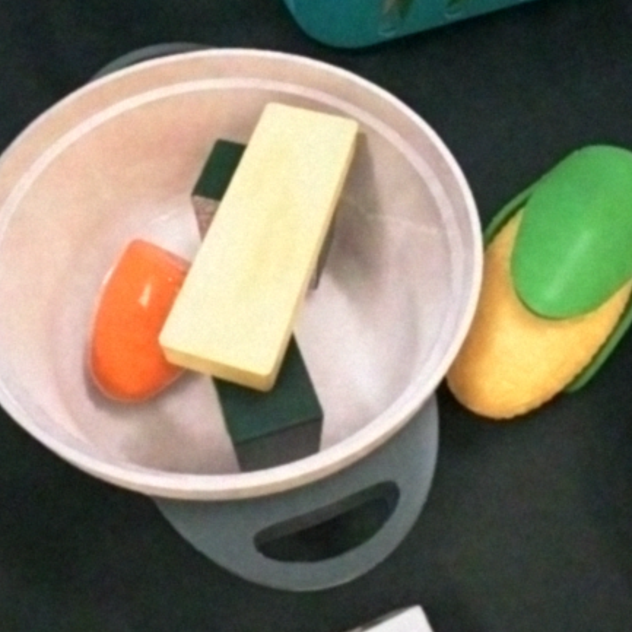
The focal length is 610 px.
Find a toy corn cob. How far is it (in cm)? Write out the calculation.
Pixel: (562, 229)
Opposite edges: (541, 185), (628, 280)
Size in pixels = √((628 − 541)² + (280 − 185)²) = 129 px
True size ≈ 3.4 cm
Depth = focal length × true size ÷ size in pixels = 610 × 3.4 ÷ 129 = 16.1 cm
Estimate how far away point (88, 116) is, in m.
0.165
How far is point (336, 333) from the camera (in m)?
0.183
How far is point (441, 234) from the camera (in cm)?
15.1
